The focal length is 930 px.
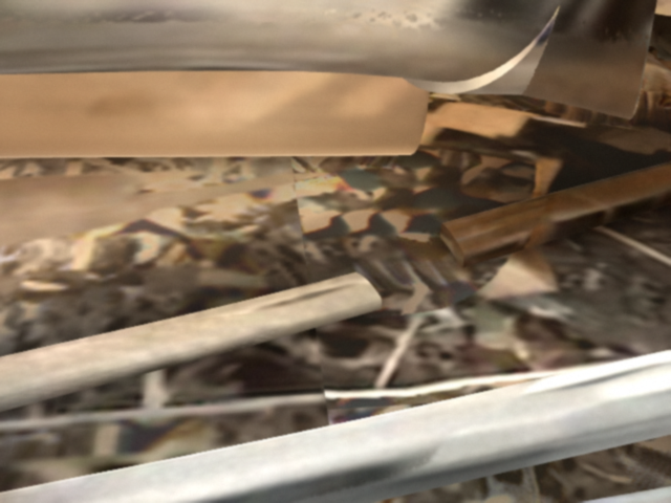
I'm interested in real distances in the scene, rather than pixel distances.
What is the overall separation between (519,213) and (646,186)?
67mm

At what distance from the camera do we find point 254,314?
0.33 meters

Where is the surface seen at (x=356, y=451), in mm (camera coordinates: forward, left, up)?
(248, -6, -53)

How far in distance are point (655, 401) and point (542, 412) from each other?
33 millimetres

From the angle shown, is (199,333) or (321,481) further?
(199,333)

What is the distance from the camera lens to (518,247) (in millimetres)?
381

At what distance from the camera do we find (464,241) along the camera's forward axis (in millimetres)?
374

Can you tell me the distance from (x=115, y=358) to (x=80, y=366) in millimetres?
12

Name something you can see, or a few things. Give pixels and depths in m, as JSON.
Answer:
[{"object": "brown bamboo slat", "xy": [554, 222], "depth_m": 0.389}, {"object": "loose pale bamboo strip", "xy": [142, 353], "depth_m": 0.315}]

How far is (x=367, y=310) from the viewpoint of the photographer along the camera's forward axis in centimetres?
34.7

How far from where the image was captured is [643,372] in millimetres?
272

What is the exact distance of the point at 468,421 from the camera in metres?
0.26

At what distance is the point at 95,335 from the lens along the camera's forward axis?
323mm

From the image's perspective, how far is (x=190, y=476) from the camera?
24.1 centimetres

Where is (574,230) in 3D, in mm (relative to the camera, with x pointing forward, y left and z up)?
(393, -100, 9)

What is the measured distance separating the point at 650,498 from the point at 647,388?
30mm

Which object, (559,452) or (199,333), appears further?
(199,333)

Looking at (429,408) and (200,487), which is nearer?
(200,487)
